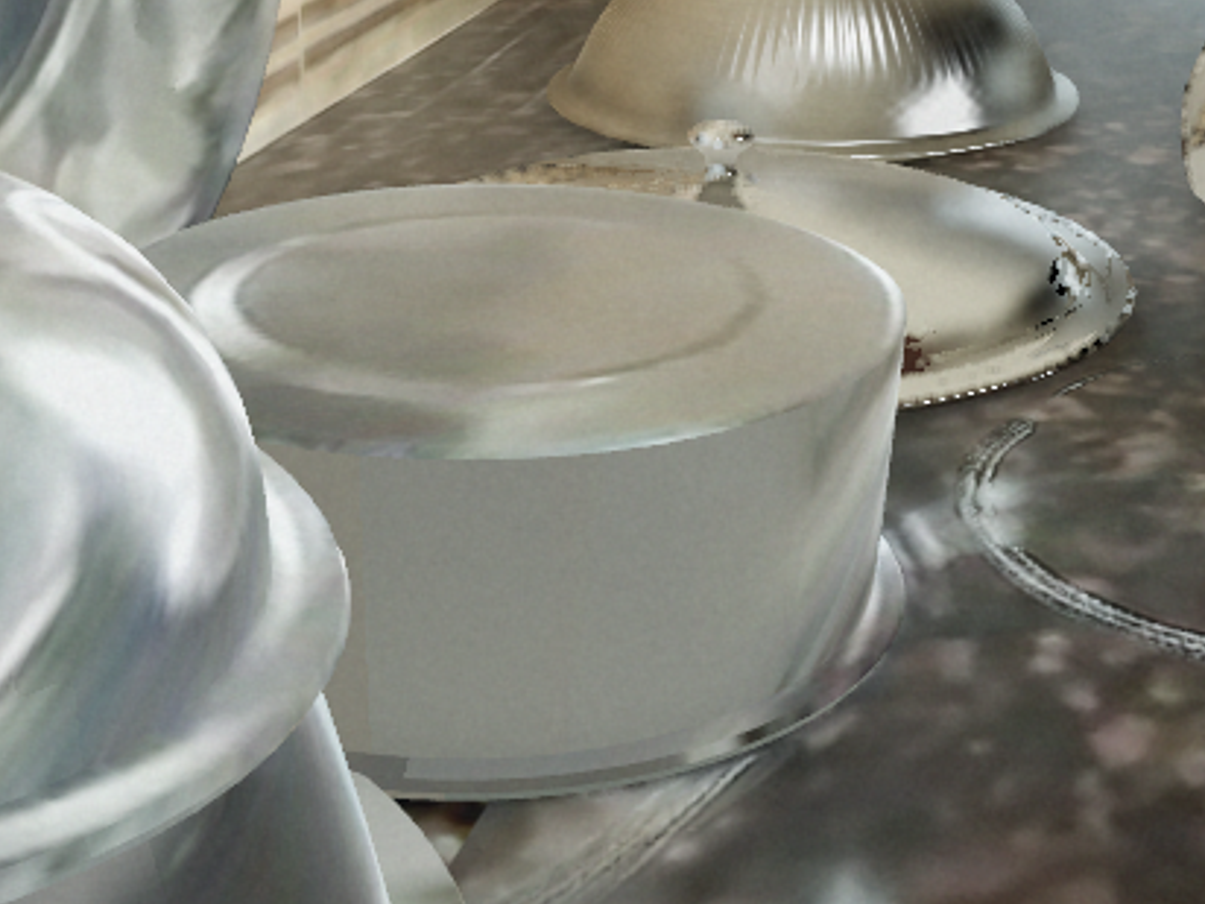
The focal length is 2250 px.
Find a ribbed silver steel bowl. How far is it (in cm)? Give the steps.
Position in the image: (770, 16)
Opposite edges: (599, 15), (1038, 42)
Apparent size = √((1038 - 599)² + (42 - 15)²) = 440 px
Real size ≈ 14.9 cm
Depth = focal length · real size / apparent size = 2250 · 14.9 / 440 = 76.2 cm
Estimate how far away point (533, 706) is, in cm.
37.2
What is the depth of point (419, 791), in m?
0.372
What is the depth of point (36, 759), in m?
0.229
